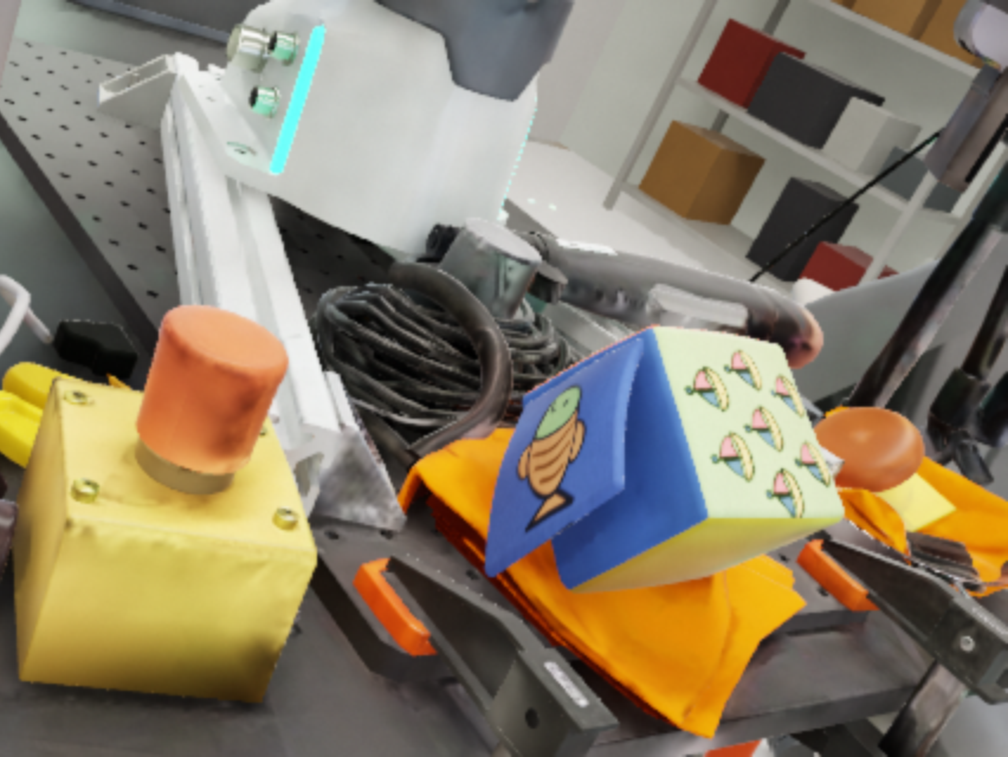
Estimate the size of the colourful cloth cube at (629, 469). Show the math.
Actual size ≈ 12.9 cm
Edge pixels: (487, 525), (801, 403)
Size in the image = √((801 − 487)² + (525 − 403)²) = 337 px
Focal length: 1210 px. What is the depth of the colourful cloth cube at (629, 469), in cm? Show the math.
Depth = focal length × actual size / size in the image = 1210 × 12.9 / 337 = 46.3 cm
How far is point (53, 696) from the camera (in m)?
0.336
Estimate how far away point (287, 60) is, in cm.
62.1
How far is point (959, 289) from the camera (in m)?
0.741
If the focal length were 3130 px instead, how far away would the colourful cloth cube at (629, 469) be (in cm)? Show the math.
Depth = focal length × actual size / size in the image = 3130 × 12.9 / 337 = 119.8 cm
